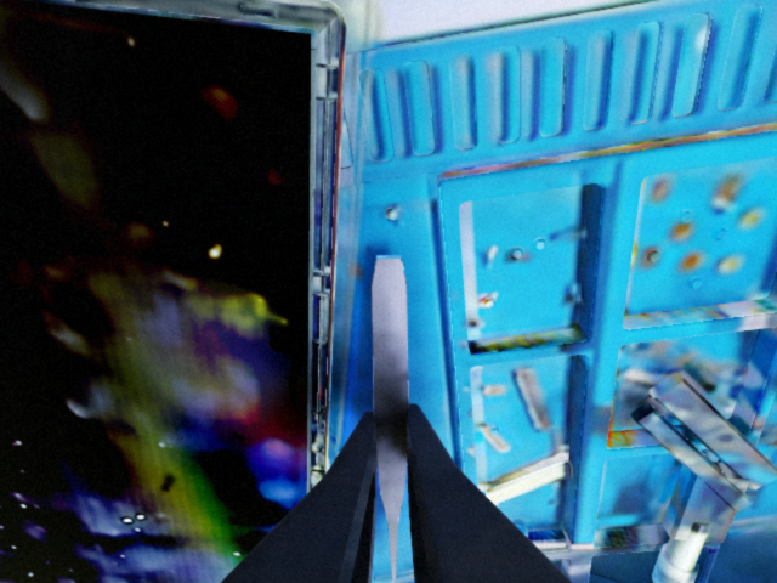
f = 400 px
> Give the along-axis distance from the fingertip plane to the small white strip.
0.005 m
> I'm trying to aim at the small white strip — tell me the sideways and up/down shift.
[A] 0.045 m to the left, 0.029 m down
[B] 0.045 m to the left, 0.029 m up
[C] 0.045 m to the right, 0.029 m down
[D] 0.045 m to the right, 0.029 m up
[C] 0.045 m to the right, 0.029 m down
